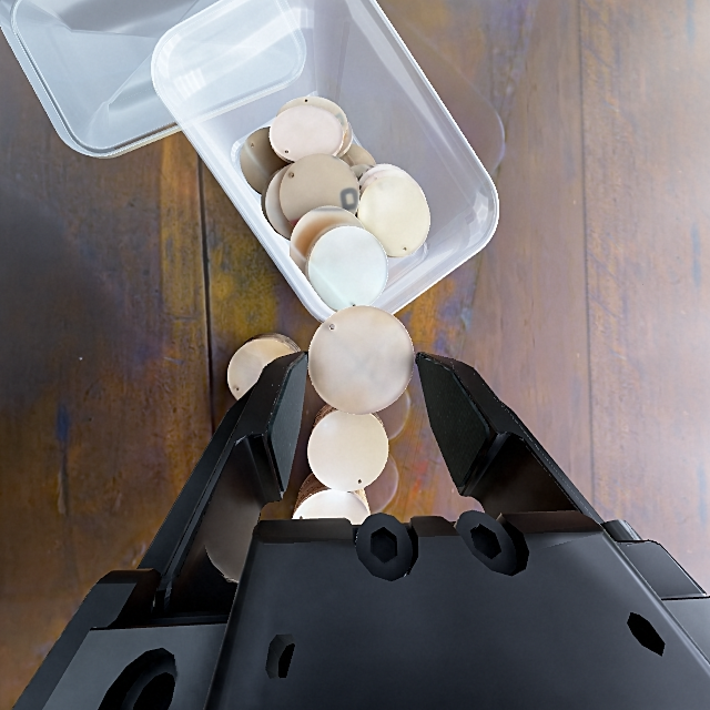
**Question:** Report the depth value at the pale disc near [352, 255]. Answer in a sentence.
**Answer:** The pale disc near [352, 255] has a depth from the camera of 13.6cm.

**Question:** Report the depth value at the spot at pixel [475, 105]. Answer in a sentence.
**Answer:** The spot at pixel [475, 105] has a depth from the camera of 17.6cm.

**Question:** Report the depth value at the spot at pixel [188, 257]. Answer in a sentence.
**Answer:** The spot at pixel [188, 257] has a depth from the camera of 16.2cm.

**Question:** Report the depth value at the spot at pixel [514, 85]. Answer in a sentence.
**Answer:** The spot at pixel [514, 85] has a depth from the camera of 17.8cm.

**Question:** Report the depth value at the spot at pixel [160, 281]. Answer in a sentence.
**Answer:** The spot at pixel [160, 281] has a depth from the camera of 16.0cm.

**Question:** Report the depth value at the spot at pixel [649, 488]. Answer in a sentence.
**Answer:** The spot at pixel [649, 488] has a depth from the camera of 18.9cm.

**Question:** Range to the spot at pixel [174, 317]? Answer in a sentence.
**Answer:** The estimated depth of the spot at pixel [174, 317] from the camera is 16.1cm.

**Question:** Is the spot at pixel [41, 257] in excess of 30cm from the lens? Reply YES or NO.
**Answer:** NO

